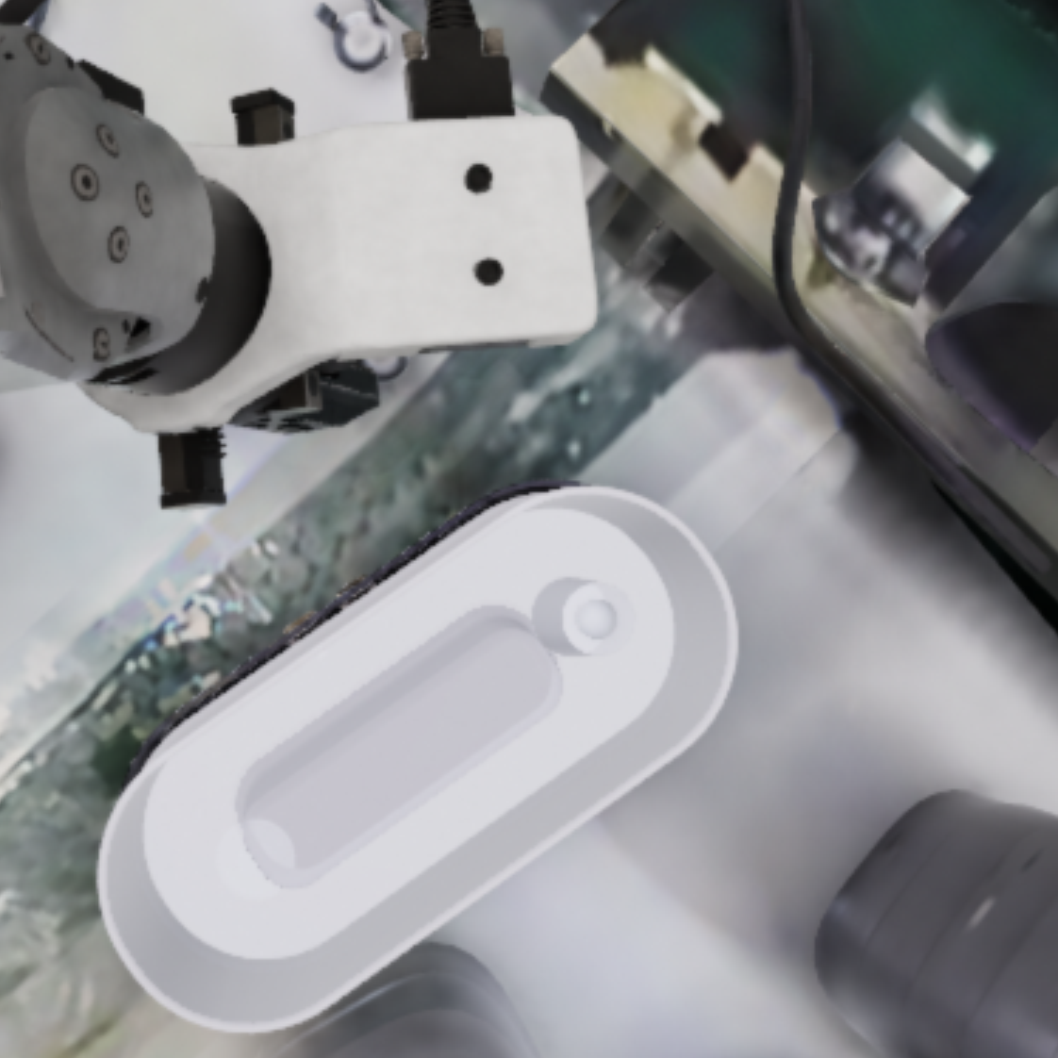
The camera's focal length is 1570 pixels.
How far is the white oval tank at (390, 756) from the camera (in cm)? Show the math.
Real span ≈ 17.4 cm
Opposite edges: (118, 952), (695, 537)
Span in pixels = √((695 − 118)² + (952 − 537)²) = 711 px
Depth = focal length × real span ÷ span in pixels = 1570 × 17.4 ÷ 711 = 38.4 cm
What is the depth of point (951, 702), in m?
0.47
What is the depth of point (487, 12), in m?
0.50
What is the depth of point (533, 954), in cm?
46.3
